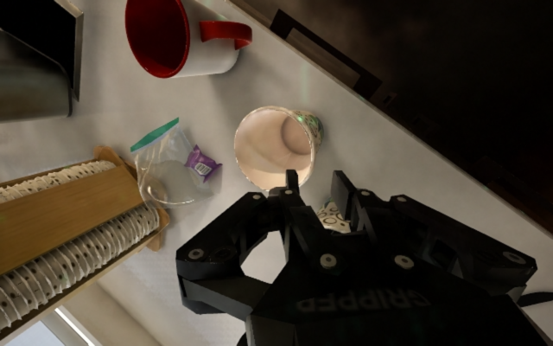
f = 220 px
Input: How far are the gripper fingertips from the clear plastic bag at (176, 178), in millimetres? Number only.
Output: 323
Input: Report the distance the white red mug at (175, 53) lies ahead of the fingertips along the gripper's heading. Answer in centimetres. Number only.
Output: 17.8
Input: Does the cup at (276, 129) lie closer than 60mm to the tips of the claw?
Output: no
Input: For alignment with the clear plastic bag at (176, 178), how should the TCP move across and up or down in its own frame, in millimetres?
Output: 214 left and 95 down
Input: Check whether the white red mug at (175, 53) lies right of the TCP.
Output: no
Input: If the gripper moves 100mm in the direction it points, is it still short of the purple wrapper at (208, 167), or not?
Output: yes
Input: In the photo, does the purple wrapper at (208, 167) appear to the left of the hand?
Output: yes
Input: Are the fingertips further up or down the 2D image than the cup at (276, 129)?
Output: down
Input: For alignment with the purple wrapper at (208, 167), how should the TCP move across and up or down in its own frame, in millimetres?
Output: 149 left and 70 down
